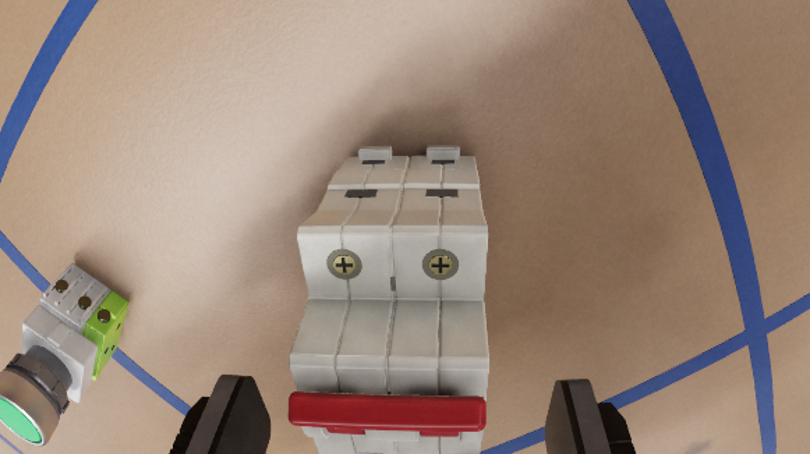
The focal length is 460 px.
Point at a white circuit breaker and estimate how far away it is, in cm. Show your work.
Location: (388, 270)
Endpoints: (302, 314), (484, 318)
Size in pixels = sqrt((484 - 302)^2 + (318 - 314)^2) = 182 px
Physical size ≈ 3.5 cm
Distance from the camera = focal length * physical size / size in pixels = 460 * 3.5 / 182 = 8.8 cm
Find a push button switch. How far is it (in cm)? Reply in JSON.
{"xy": [71, 325], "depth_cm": 13.1}
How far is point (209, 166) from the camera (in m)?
0.124
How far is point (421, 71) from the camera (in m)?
0.109
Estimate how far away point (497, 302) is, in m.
0.154
